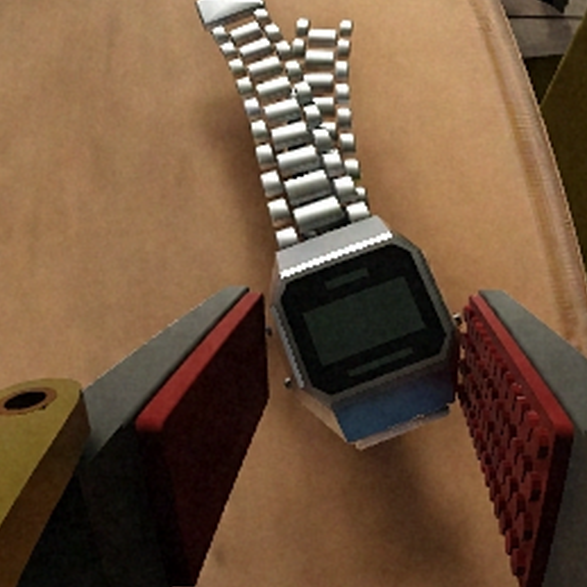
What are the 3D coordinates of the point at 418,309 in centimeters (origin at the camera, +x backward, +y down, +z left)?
(-10.3, 0.3, -2.2)

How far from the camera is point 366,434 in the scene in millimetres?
101

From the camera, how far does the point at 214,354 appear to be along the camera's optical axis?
0.074 metres

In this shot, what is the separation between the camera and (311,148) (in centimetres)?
12.4

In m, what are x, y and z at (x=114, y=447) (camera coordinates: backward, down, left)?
(-0.049, 0.013, 0.016)

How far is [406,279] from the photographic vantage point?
10.5 cm

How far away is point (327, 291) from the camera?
0.106 metres

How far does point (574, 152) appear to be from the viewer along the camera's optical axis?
40.7cm

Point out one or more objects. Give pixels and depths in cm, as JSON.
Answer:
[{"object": "silver wristwatch", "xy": [375, 361], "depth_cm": 10.1}]

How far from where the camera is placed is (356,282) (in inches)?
4.17

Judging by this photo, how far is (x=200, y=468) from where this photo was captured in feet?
0.214
